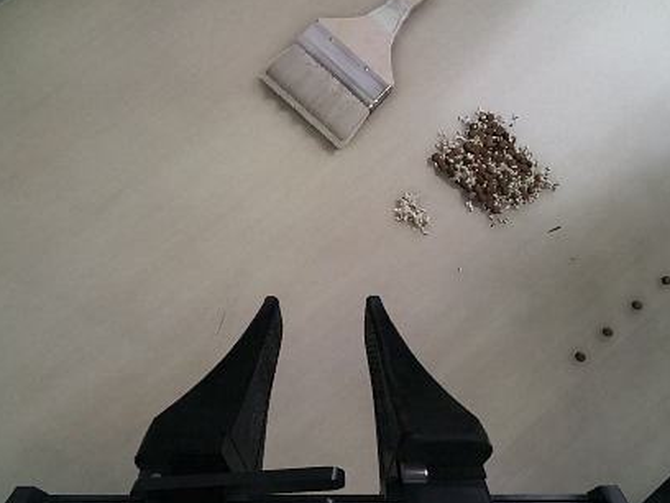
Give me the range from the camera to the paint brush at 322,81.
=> 10.1 inches
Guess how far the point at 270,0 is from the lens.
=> 10.7 inches
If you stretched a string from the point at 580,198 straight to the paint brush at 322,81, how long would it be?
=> 10.1 inches
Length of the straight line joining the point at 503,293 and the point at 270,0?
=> 13.5 inches
